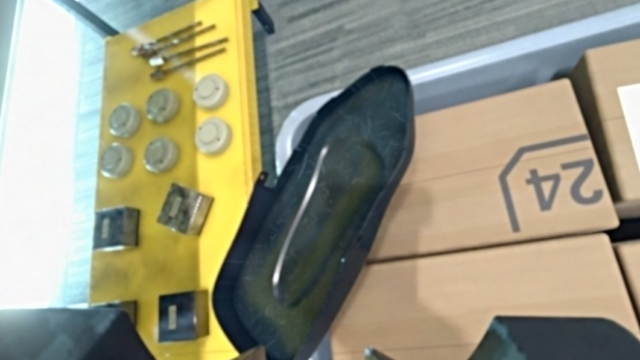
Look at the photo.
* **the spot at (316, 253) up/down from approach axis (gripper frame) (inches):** down 3
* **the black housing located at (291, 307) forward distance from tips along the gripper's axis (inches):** 6
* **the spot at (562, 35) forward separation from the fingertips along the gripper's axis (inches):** 10
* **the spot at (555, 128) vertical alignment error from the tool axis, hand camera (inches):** up 2
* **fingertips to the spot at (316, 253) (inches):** 8
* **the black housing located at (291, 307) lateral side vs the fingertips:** left
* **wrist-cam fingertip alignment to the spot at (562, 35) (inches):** right 10, up 5
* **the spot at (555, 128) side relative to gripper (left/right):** right
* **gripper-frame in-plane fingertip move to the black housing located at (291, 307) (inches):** left 1, down 5
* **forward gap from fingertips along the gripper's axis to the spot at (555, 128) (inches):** 7
